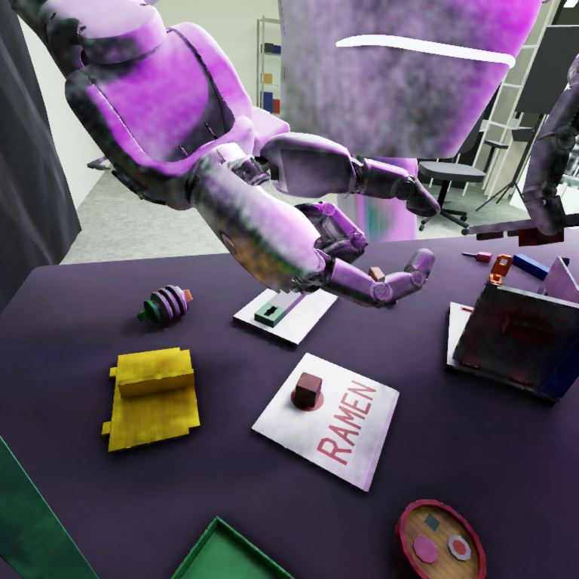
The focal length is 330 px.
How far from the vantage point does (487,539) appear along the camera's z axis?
0.21 metres

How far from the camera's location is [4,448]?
9.6cm

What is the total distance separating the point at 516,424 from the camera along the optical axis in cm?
28.7

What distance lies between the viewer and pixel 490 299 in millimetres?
289

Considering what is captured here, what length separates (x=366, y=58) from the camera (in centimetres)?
40.3

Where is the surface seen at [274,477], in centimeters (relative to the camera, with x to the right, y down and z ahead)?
(-1.1, 13.6, 23.5)

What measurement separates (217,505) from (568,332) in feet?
1.01

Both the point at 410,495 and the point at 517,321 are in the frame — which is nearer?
the point at 410,495

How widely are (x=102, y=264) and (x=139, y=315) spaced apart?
18.4 centimetres

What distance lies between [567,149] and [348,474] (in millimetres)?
255

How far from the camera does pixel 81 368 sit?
309 millimetres

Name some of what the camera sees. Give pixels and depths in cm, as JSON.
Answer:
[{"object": "yellow panel", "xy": [149, 391], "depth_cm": 28.2}, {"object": "spring", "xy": [170, 304], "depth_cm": 35.5}, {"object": "white ramen panel", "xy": [369, 405], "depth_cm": 28.9}]

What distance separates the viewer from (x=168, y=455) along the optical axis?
244 millimetres

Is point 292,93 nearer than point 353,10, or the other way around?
point 353,10

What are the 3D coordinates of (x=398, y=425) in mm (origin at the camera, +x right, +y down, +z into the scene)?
(93, 116, 278)

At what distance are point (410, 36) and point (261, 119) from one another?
0.25 m

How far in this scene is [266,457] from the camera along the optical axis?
248 millimetres
